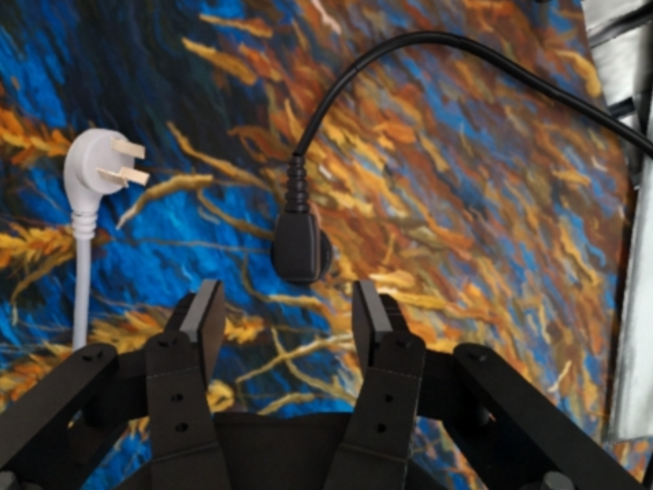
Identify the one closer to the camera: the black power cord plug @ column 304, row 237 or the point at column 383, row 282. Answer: The black power cord plug @ column 304, row 237 is closest.
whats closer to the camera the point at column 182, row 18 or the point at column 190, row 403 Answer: The point at column 190, row 403 is nearer.
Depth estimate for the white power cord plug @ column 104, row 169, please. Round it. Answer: I'd say 22 centimeters.
